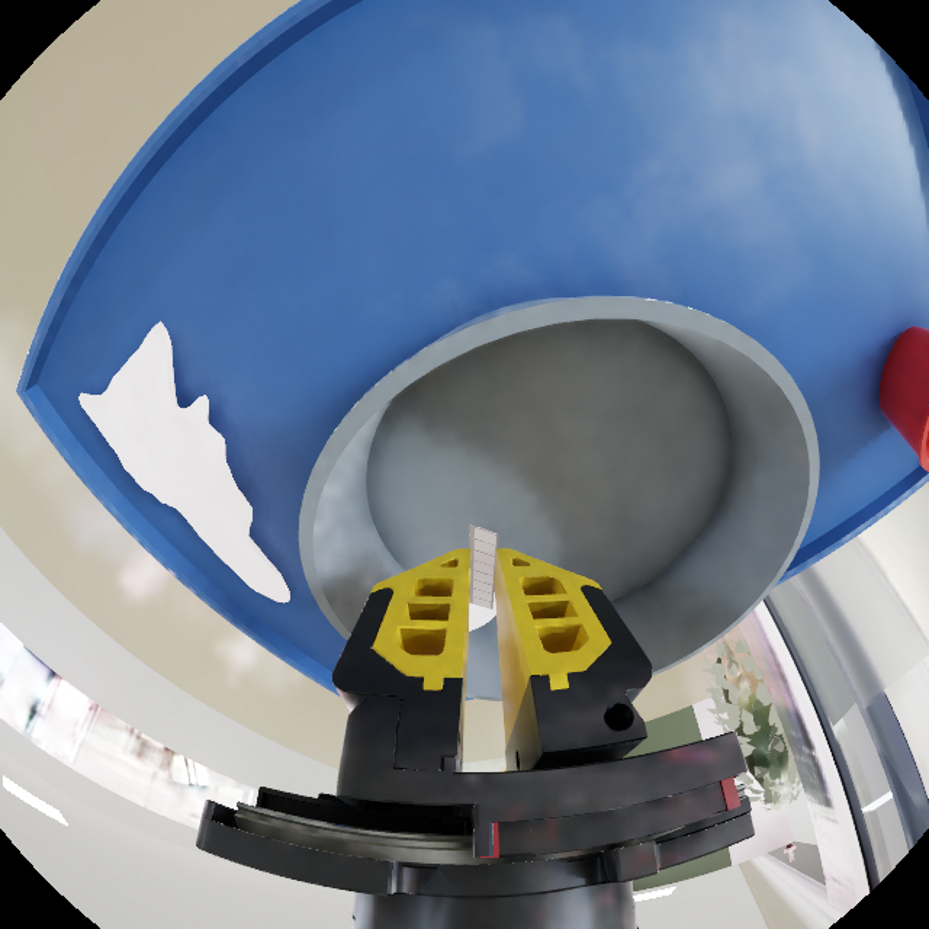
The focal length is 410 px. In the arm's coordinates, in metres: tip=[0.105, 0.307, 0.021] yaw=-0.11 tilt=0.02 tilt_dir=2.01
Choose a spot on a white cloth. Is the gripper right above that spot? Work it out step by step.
White cloth: at (156, 434)
Going straight down, the gripper lands at: (480, 500)
Error right in the image ≈ -0.140 m
Error up in the image ≈ 0.034 m
Image right, in the arm's axes = (cos(yaw), sin(yaw)) = (cos(-0.11), sin(-0.11)) = (0.994, -0.110)
Image up, in the arm's axes = (-sin(yaw), cos(yaw)) = (0.110, 0.994)
Move = error right × image right + error up × image up = -0.140 × (0.994, -0.110) + 0.034 × (0.110, 0.994) = (-0.135, 0.049) m
Target = tip + move = (0.105, 0.307) + (-0.135, 0.049) = (-0.030, 0.356) m
Distance to move = √((-0.135)² + 0.049²) = 0.144 m
Lined up (within 0.02 m)? 0.144 ≥ 0.02, so no
